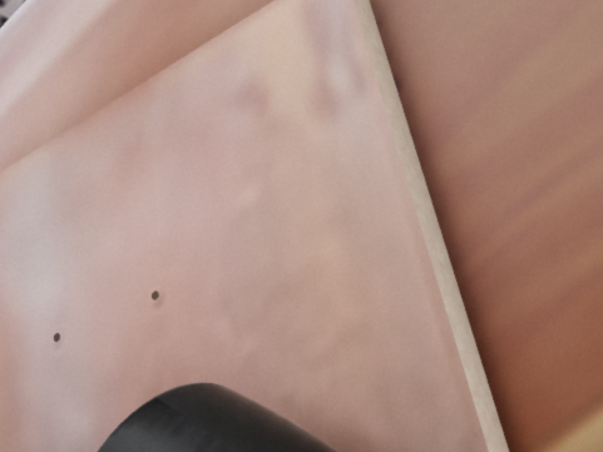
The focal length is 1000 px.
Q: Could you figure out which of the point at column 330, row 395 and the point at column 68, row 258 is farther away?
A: The point at column 68, row 258.
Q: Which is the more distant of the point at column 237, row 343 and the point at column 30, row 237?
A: The point at column 30, row 237.
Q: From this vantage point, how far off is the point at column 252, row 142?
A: 0.271 m.
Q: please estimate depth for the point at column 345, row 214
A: 0.248 m.
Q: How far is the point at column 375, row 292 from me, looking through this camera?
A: 0.237 m.
